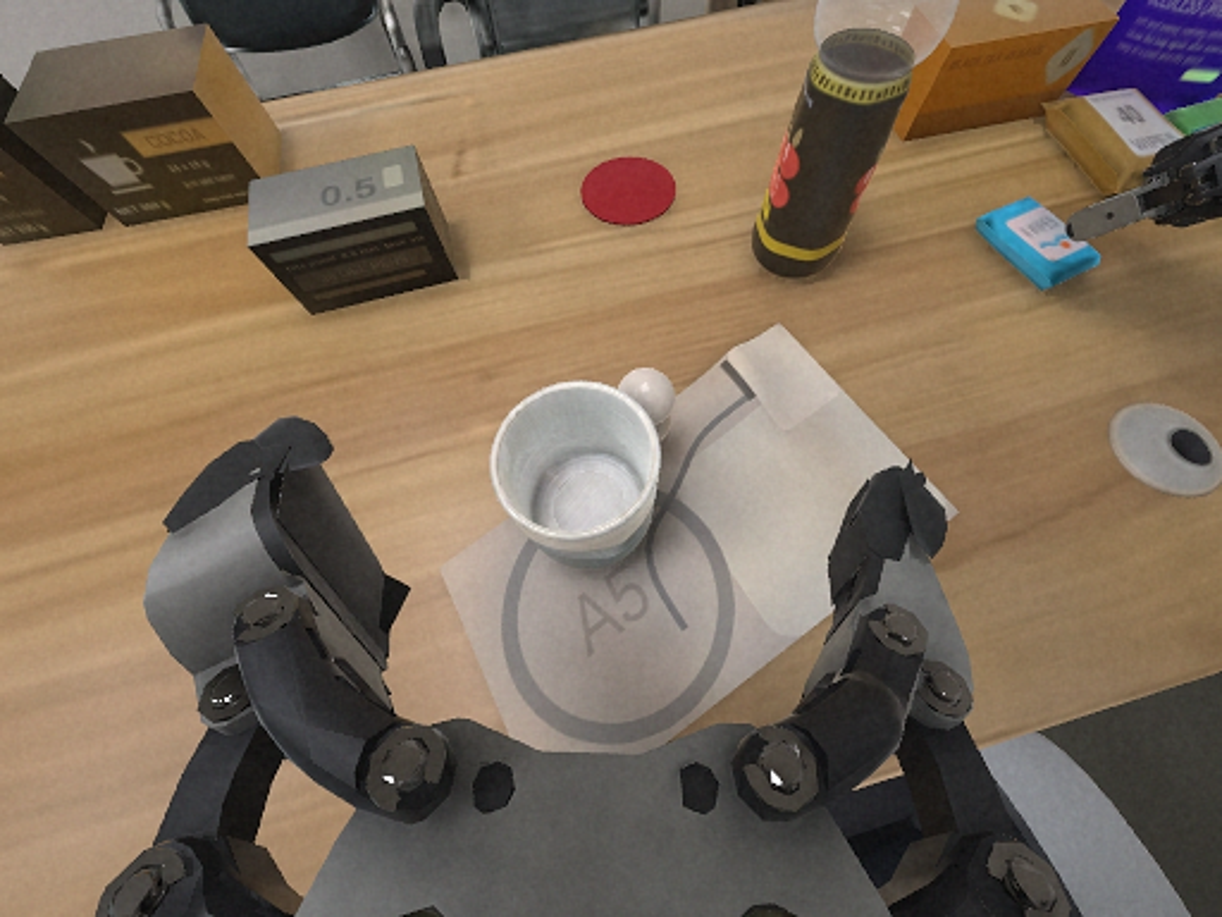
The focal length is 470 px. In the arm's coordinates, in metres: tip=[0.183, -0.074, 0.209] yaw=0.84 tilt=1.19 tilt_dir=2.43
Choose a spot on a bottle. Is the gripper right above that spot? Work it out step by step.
Bottle: pixel (819, 130)
Spot straight below the gripper: (621, 569)
Gap right in the picture ≈ 0.131 m
Gap up in the picture ≈ 0.256 m
Picture right, in the arm's axes = (cos(yaw), sin(yaw)) = (cos(0.84), sin(0.84)) = (0.667, 0.745)
Picture up, in the arm's axes = (-sin(yaw), cos(yaw)) = (-0.745, 0.667)
Move = gap right × picture right + gap up × picture up = 0.131 × (0.667, 0.745) + 0.256 × (-0.745, 0.667) = (-0.103, 0.268) m
Target = tip + move = (0.183, -0.074) + (-0.103, 0.268) = (0.080, 0.194) m
Distance to move = √((-0.103)² + 0.268²) = 0.287 m
Lined up (within 0.02 m)? 0.287 ≥ 0.02, so no
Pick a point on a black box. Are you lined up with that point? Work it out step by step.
Black box: pixel (349, 232)
Spot straight below the gripper: (621, 569)
Gap right in the picture ≈ -0.202 m
Gap up in the picture ≈ 0.240 m
Picture right, in the arm's axes = (cos(yaw), sin(yaw)) = (cos(0.84), sin(0.84)) = (0.667, 0.745)
Picture up, in the arm's axes = (-sin(yaw), cos(yaw)) = (-0.745, 0.667)
Move = gap right × picture right + gap up × picture up = -0.202 × (0.667, 0.745) + 0.240 × (-0.745, 0.667) = (-0.314, 0.010) m
Target = tip + move = (0.183, -0.074) + (-0.314, 0.010) = (-0.131, -0.064) m
Distance to move = √((-0.314)² + 0.010²) = 0.314 m
Lined up (within 0.02 m)? 0.314 ≥ 0.02, so no
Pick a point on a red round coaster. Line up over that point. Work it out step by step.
Red round coaster: pixel (636, 199)
Spot straight below the gripper: (621, 569)
Gap right in the picture ≈ 0.016 m
Gap up in the picture ≈ 0.346 m
Picture right, in the arm's axes = (cos(yaw), sin(yaw)) = (cos(0.84), sin(0.84)) = (0.667, 0.745)
Picture up, in the arm's axes = (-sin(yaw), cos(yaw)) = (-0.745, 0.667)
Move = gap right × picture right + gap up × picture up = 0.016 × (0.667, 0.745) + 0.346 × (-0.745, 0.667) = (-0.247, 0.243) m
Target = tip + move = (0.183, -0.074) + (-0.247, 0.243) = (-0.064, 0.169) m
Distance to move = √((-0.247)² + 0.243²) = 0.346 m
Lined up to begin with (within 0.02 m)? 0.346 ≥ 0.02, so no
